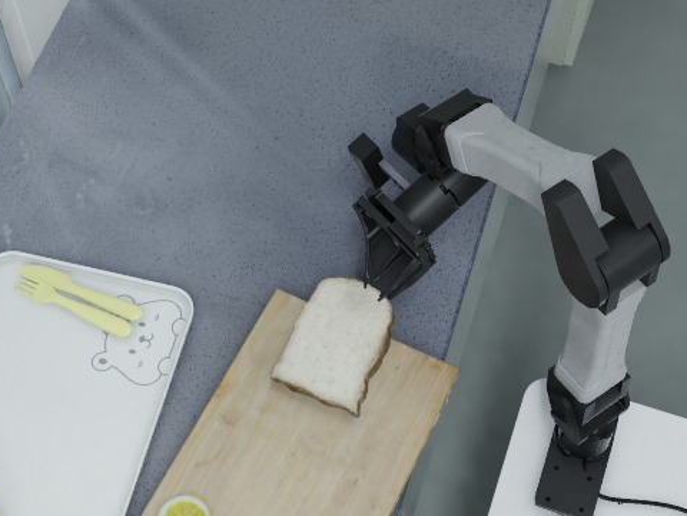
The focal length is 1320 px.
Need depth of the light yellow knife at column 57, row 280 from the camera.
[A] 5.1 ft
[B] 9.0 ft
A
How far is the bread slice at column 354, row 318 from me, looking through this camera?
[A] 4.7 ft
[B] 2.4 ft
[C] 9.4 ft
A
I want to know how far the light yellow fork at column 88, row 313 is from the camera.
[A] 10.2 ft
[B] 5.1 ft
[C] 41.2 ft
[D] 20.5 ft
B
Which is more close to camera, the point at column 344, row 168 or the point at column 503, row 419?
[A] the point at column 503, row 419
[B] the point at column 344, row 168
B
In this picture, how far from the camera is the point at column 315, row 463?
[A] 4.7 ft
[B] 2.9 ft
A
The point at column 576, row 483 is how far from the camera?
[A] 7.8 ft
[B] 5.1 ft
B
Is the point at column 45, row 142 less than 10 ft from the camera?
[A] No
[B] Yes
B
